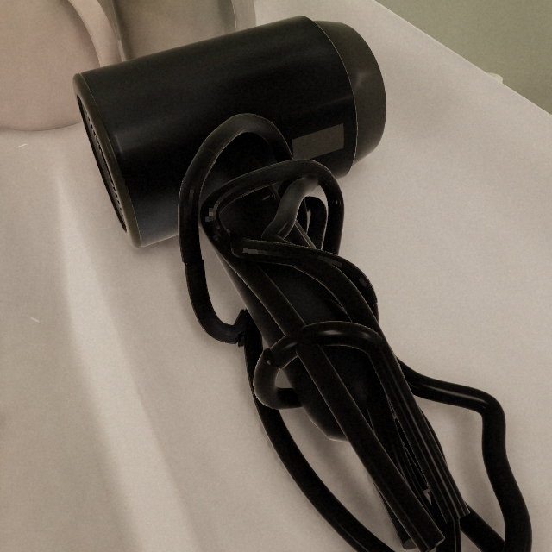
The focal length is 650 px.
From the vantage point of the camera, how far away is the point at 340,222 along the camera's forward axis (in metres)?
0.259

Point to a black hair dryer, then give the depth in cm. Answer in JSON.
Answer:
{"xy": [189, 254], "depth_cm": 21.1}

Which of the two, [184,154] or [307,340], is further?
[184,154]

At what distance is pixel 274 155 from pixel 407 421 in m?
0.125

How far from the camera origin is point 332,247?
249 millimetres

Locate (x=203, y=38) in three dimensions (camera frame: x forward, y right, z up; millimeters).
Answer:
(372, -41, 135)

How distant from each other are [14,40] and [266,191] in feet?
0.595

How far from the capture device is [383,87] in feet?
0.895

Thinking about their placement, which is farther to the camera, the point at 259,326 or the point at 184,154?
the point at 184,154

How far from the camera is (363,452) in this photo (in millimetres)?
161

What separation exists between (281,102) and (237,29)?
11.9 cm

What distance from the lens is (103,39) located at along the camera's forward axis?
322 millimetres

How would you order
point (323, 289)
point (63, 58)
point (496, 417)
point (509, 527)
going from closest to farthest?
point (509, 527) < point (496, 417) < point (323, 289) < point (63, 58)

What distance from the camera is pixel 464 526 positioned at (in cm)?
17.8

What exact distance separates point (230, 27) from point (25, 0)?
11.3cm

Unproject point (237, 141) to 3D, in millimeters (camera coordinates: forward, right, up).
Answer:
(250, -15, 51)

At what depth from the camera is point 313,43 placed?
26.2 cm

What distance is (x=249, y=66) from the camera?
253mm
